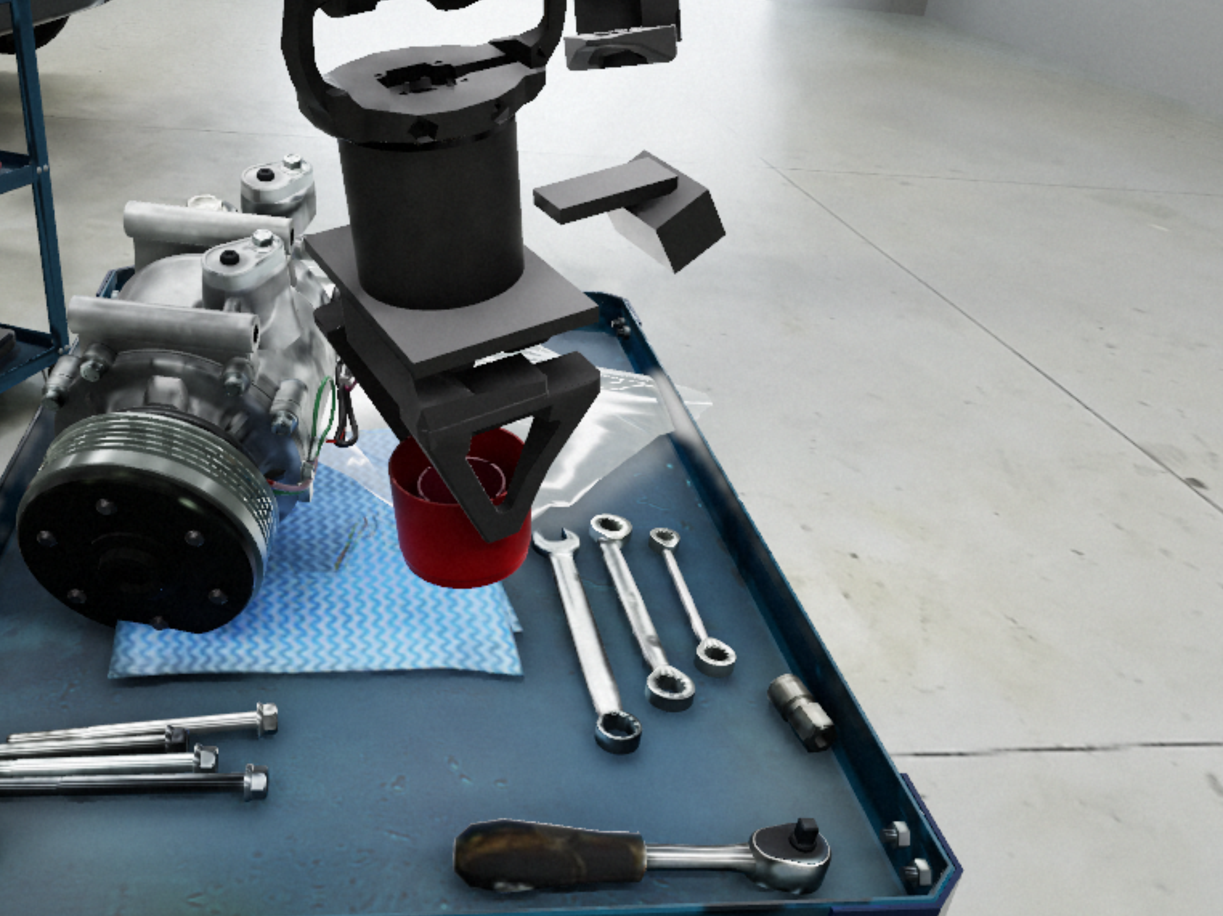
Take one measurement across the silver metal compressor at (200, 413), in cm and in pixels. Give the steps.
Real size ~ 22.4 cm
Endpoints: (156, 630), (251, 167)
Size in pixels = sqrt((251 - 156)**2 + (630 - 167)**2) = 473 px
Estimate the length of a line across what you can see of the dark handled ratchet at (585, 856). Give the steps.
Real size ~ 14.2 cm
Endpoints: (453, 856), (831, 856)
Size in pixels = 831 - 453 = 378 px
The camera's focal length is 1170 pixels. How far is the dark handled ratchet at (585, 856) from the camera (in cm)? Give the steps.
Distance = focal length * real size / size in pixels = 1170 * 14.2 / 378 = 44.0 cm
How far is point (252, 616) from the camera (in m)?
0.55
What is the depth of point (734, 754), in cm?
50.7
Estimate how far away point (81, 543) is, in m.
0.49
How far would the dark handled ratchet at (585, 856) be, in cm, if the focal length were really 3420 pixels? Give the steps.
Distance = focal length * real size / size in pixels = 3420 * 14.2 / 378 = 128.5 cm
